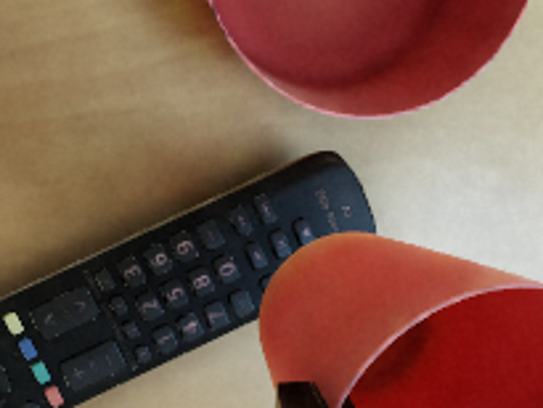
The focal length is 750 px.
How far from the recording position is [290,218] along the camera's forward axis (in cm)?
28.4

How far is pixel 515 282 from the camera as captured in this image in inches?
6.18

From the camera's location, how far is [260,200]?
10.95 inches

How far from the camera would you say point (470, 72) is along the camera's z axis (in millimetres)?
275

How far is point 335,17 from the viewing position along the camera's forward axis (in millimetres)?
302

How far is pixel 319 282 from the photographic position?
19.5 cm

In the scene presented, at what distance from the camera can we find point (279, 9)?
0.295 m

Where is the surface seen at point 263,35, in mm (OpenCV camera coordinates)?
(-5, -63, 295)

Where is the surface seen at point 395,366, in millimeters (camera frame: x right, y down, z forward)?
(39, 54, 249)

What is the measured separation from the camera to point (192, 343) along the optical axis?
28.1cm

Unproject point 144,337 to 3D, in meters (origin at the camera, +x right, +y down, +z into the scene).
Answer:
(-0.048, 0.050, 0.275)

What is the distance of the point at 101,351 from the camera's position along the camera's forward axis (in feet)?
0.883
